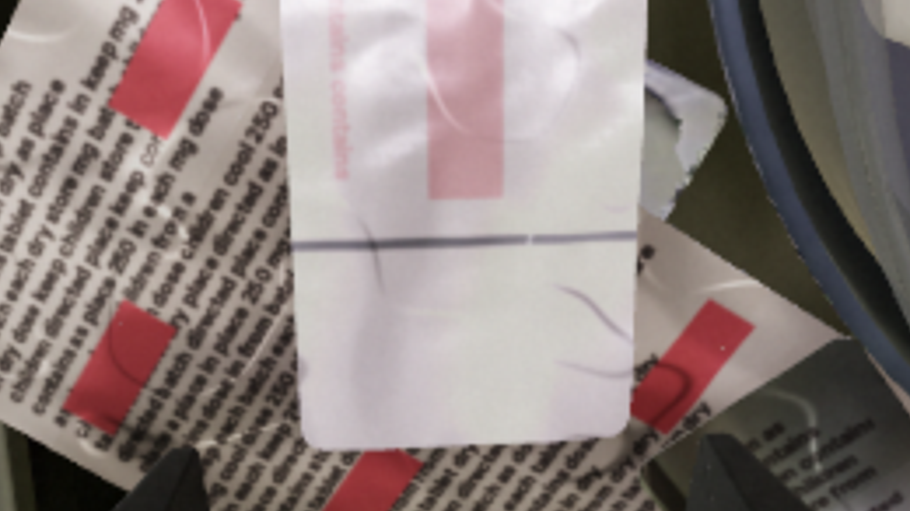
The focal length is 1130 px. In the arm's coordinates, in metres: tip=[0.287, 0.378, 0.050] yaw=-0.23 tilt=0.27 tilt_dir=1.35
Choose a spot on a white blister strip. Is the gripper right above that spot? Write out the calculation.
White blister strip: pixel (446, 239)
Spot straight below the gripper: (444, 394)
Error right in the picture ≈ 0.001 m
Error up in the picture ≈ 0.020 m
Picture right, in the arm's axes = (cos(yaw), sin(yaw)) = (cos(-0.23), sin(-0.23)) = (0.974, -0.228)
Picture up, in the arm's axes = (-sin(yaw), cos(yaw)) = (0.228, 0.974)
Move = error right · picture right + error up · picture up = 0.001 · (0.974, -0.228) + 0.020 · (0.228, 0.974) = (0.006, 0.019) m
New position = tip + move = (0.287, 0.378) + (0.006, 0.019) = (0.293, 0.397) m
Length of the move = √(0.006² + 0.019²) = 0.01992 m
Lined up (within 0.02 m)? 0.01992 < 0.02, so yes
